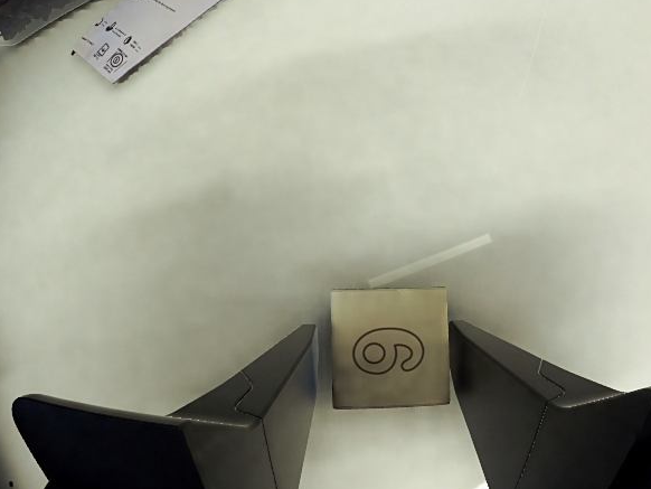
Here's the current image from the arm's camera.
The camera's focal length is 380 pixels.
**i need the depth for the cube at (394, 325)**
I'd estimate 93 mm.

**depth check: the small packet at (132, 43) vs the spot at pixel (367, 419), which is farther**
Probably the small packet at (132, 43).

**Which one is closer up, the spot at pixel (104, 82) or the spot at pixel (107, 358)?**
Going with the spot at pixel (107, 358).

